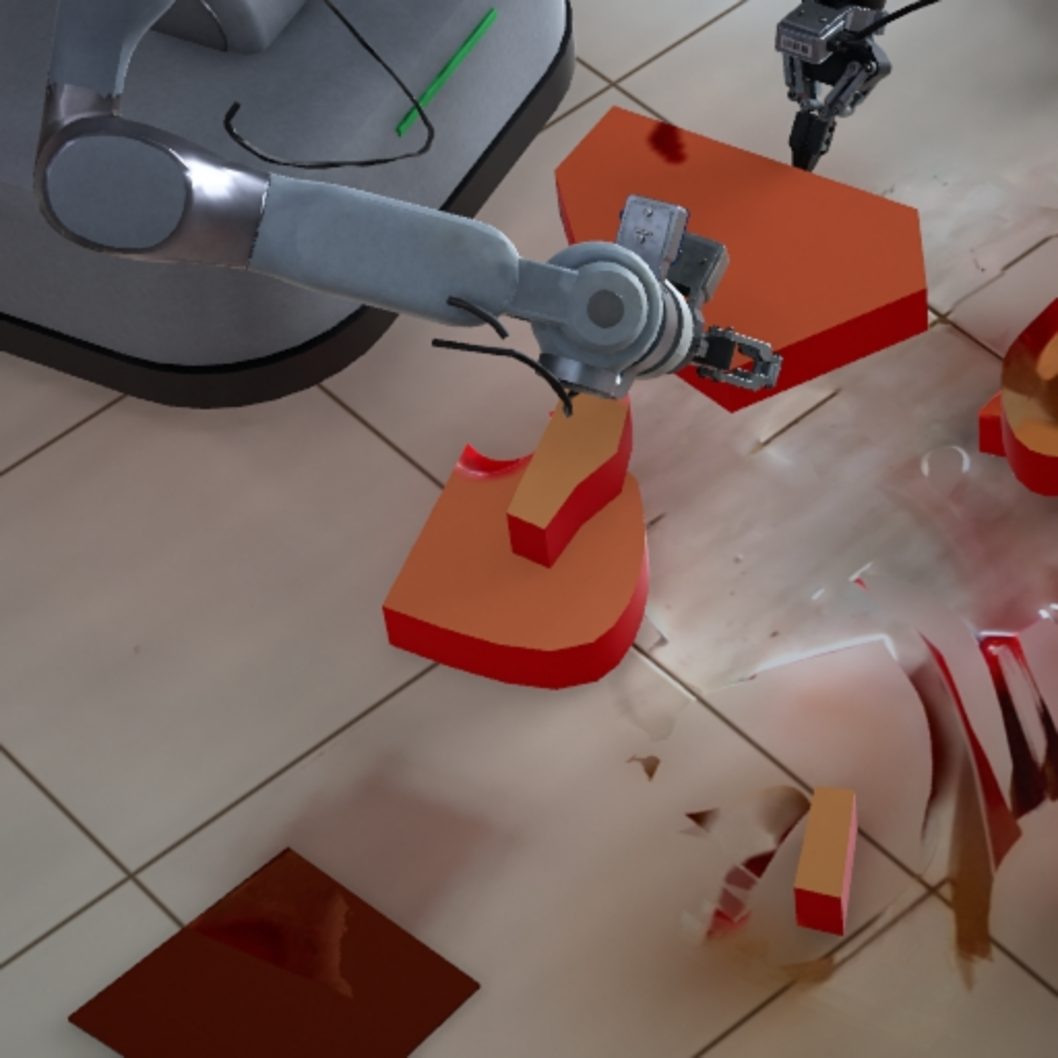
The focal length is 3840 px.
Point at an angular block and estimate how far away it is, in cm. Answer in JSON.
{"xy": [544, 519], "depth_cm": 293.1}
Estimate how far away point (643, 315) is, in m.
2.69
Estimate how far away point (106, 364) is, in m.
3.10
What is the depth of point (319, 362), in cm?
309.3
